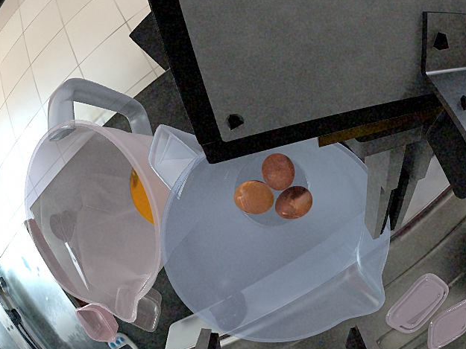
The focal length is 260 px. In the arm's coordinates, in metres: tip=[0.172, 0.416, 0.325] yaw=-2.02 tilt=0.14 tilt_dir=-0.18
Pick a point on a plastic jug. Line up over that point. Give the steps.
Plastic jug: at (91, 245)
Spot straight below the gripper: (274, 204)
Gap right in the image ≈ -0.176 m
Gap up in the image ≈ -0.014 m
Image right, in the arm's axes = (cos(yaw), sin(yaw)) = (cos(-2.02), sin(-2.02)) = (-0.434, -0.901)
Image up, in the arm's axes = (-sin(yaw), cos(yaw)) = (0.901, -0.434)
Move = gap right * image right + gap up * image up = -0.176 * (-0.434, -0.901) + (-0.014) * (0.901, -0.434) = (0.064, 0.165) m
Goal = tip + move = (0.172, 0.416) + (0.064, 0.165) = (0.236, 0.581) m
Distance to move = sqrt(0.064^2 + 0.165^2) = 0.177 m
Lined up before the move (within 0.02 m)? 0.177 >= 0.02, so no
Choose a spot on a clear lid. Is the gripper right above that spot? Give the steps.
Clear lid: at (451, 329)
Spot straight below the gripper: (274, 204)
Gap right in the image ≈ 0.263 m
Gap up in the image ≈ -0.177 m
Image right, in the arm's axes = (cos(yaw), sin(yaw)) = (cos(-2.02), sin(-2.02)) = (-0.434, -0.901)
Image up, in the arm's axes = (-sin(yaw), cos(yaw)) = (0.901, -0.434)
Move = gap right * image right + gap up * image up = 0.263 * (-0.434, -0.901) + (-0.177) * (0.901, -0.434) = (-0.274, -0.160) m
Goal = tip + move = (0.172, 0.416) + (-0.274, -0.160) = (-0.102, 0.256) m
Distance to move = sqrt((-0.274)^2 + (-0.160)^2) = 0.317 m
Lined up (within 0.02 m)? 0.317 >= 0.02, so no
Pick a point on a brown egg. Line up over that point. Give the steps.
Brown egg: at (284, 173)
Spot straight below the gripper: (274, 204)
Gap right in the image ≈ 0.011 m
Gap up in the image ≈ 0.049 m
Image right, in the arm's axes = (cos(yaw), sin(yaw)) = (cos(-2.02), sin(-2.02)) = (-0.434, -0.901)
Image up, in the arm's axes = (-sin(yaw), cos(yaw)) = (0.901, -0.434)
Move = gap right * image right + gap up * image up = 0.011 * (-0.434, -0.901) + 0.049 * (0.901, -0.434) = (0.039, -0.031) m
Goal = tip + move = (0.172, 0.416) + (0.039, -0.031) = (0.211, 0.385) m
Distance to move = sqrt(0.039^2 + (-0.031)^2) = 0.050 m
Lined up before the move (within 0.02 m)? 0.050 >= 0.02, so no
